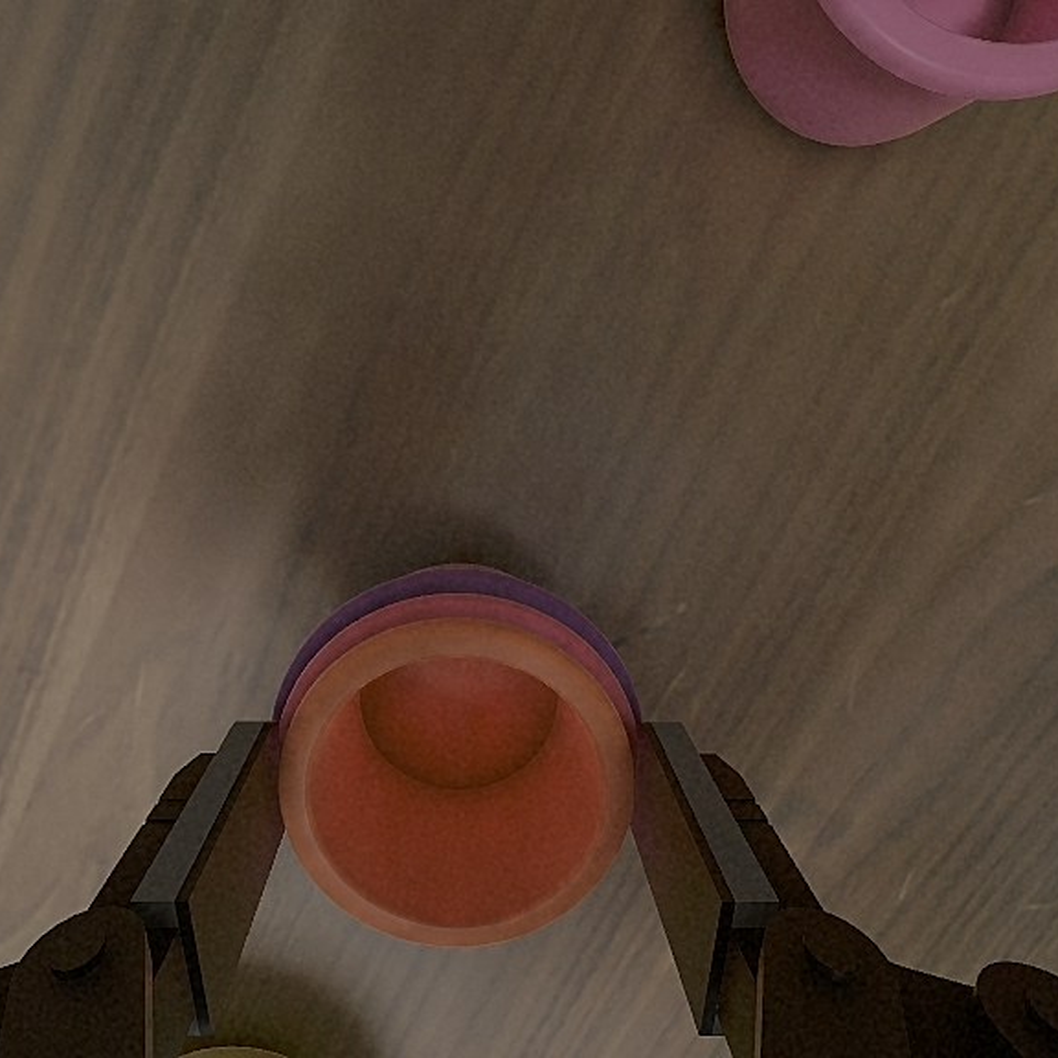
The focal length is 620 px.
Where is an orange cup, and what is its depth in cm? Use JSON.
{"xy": [518, 827], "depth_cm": 12.4}
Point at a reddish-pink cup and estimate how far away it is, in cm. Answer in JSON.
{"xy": [353, 634], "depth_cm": 10.3}
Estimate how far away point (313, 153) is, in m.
0.13
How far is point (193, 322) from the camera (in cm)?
14.0
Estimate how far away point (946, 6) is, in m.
0.12
